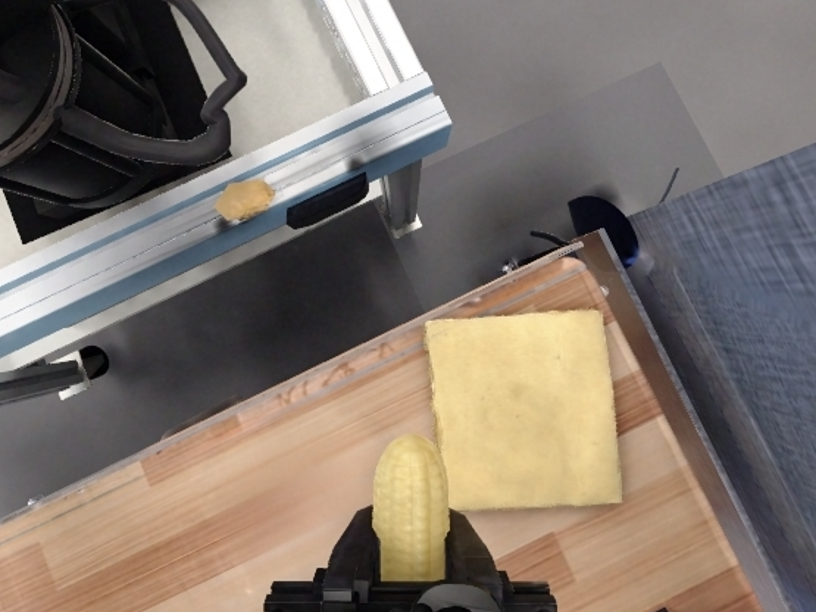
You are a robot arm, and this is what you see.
sideways and up-down gripper shift to the yellow cloth at (519,442) - Right: 2.5 inches, up: 0.9 inches.
depth reading for the yellow cloth at (519,442) - 9.4 inches.
